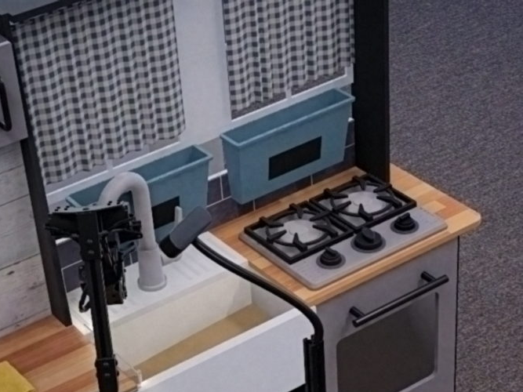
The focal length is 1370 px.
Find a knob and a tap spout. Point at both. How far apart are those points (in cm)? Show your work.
Knob: pixel (363, 239), depth ≈ 225.8 cm
Tap spout: pixel (121, 183), depth ≈ 208.6 cm
Gap across the image ≈ 39.5 cm
Depth gap = 225.8 - 208.6 = 17.2 cm
Straight-line distance = √(gap across the image² + depth gap²) = √(39.5² + 17.2²) = 43.1 cm
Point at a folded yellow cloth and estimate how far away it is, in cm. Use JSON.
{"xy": [11, 389], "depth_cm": 203.2}
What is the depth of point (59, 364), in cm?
208.6
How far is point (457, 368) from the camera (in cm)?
283.3
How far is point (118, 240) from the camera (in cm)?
205.1
